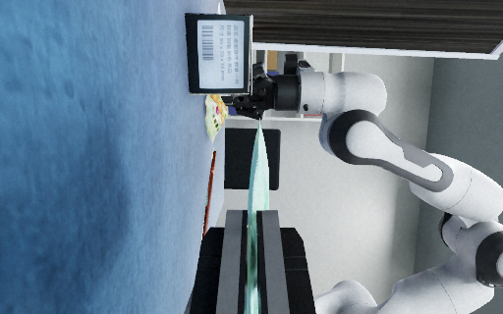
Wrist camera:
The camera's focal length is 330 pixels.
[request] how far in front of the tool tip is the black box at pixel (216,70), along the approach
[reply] 0.340m
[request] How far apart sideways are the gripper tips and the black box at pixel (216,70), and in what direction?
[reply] left: 0.046m
